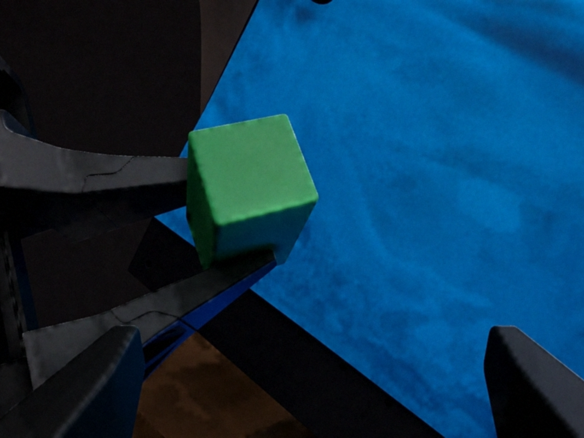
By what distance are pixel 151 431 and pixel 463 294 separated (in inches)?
22.31

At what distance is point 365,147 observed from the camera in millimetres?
317

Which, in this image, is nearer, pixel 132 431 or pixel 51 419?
pixel 51 419

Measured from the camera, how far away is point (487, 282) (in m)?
0.28

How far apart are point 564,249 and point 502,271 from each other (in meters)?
0.03

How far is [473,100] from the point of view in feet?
0.96

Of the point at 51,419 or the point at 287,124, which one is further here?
the point at 287,124

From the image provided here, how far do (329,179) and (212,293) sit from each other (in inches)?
6.04

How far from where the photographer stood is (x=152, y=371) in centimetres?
20.8

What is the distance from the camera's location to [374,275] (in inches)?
12.17

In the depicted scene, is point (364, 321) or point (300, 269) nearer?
point (364, 321)

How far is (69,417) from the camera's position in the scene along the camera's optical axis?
8.1cm

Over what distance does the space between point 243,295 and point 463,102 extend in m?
0.16

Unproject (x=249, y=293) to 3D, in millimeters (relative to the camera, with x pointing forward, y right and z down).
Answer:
(353, -24, 43)

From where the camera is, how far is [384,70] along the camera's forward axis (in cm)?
31.5

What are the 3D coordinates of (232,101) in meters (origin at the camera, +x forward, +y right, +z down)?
(0.363, -0.035, -0.070)

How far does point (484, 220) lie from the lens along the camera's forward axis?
0.935ft
